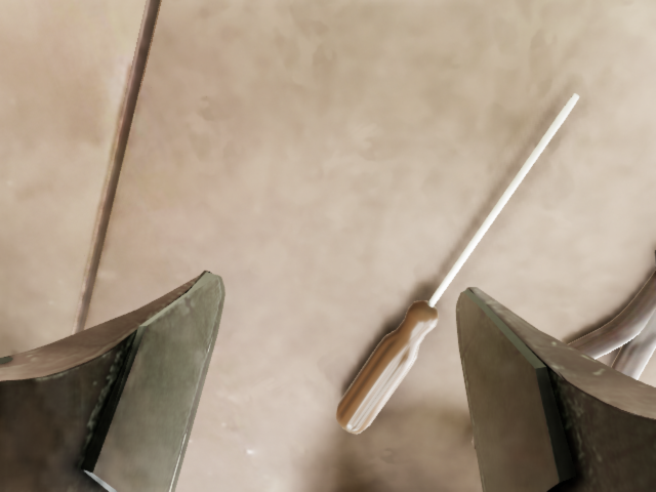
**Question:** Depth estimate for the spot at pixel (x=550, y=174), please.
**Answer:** About 0.192 m from the camera.

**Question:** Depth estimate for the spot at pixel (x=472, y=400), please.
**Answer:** About 0.130 m from the camera.

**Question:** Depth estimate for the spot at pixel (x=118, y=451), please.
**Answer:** About 0.088 m from the camera.

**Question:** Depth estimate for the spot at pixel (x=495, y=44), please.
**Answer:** About 0.179 m from the camera.

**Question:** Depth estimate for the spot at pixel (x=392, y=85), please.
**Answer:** About 0.187 m from the camera.

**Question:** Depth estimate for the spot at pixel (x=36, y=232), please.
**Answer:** About 0.219 m from the camera.

